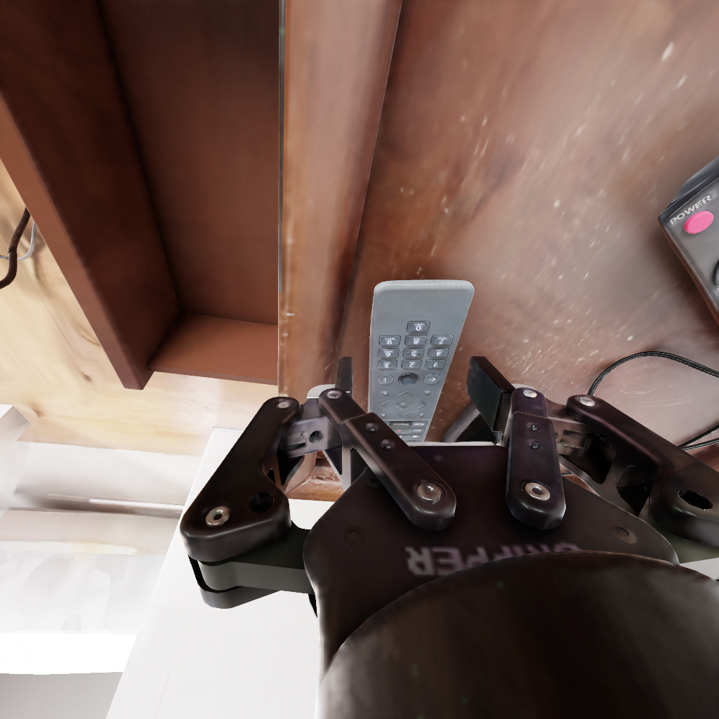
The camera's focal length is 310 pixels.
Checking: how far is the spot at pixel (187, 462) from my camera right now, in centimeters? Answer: 166.0 centimeters.
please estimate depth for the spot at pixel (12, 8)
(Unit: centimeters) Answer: 13.2 centimeters.
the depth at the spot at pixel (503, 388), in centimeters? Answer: 13.0 centimeters.
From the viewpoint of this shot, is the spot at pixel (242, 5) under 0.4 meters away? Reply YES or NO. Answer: YES.
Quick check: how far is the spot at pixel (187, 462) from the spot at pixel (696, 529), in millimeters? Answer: 1942 millimeters.
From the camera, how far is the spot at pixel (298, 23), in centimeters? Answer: 7.9 centimeters.
